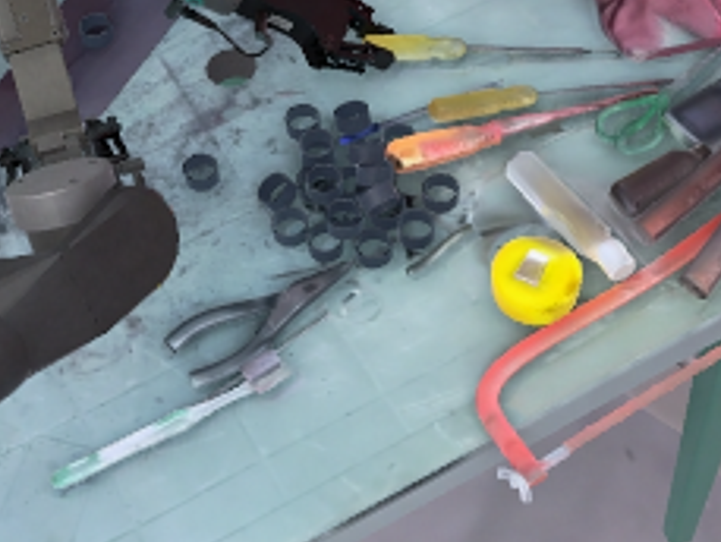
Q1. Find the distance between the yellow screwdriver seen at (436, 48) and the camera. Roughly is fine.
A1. 43 inches

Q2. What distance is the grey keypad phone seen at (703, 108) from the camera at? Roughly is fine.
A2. 42 inches

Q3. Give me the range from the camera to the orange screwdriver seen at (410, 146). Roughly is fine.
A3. 40 inches

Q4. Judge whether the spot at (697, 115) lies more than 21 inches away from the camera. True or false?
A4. true

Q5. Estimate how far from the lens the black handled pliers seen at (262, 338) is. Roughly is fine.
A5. 38 inches

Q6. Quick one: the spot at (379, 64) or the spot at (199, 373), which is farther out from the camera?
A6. the spot at (379, 64)

